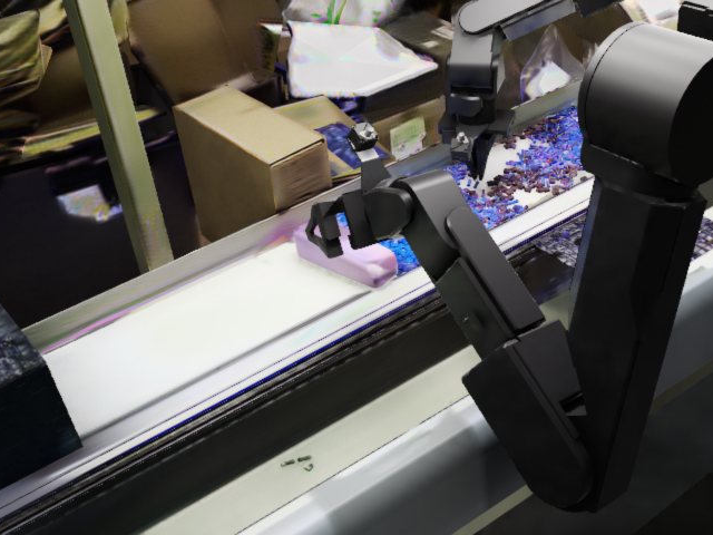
Between the conveyor rail at pixel (x=162, y=436) and the long brown carton at pixel (x=261, y=154), the one that lies farther from the camera is the long brown carton.
Between the spot at pixel (x=17, y=507) and the spot at pixel (x=197, y=347), the one that lies farther from the camera is the spot at pixel (x=197, y=347).
Between the spot at pixel (x=490, y=16) and the spot at pixel (x=576, y=514), the one that lies farther from the camera is the spot at pixel (x=576, y=514).
Between the spot at pixel (x=497, y=484) and the spot at pixel (x=77, y=176), the one that lies farther from the camera is the spot at pixel (x=77, y=176).
The distance from the camera to the spot at pixel (x=211, y=302) is one hundred thirty-six centimetres.
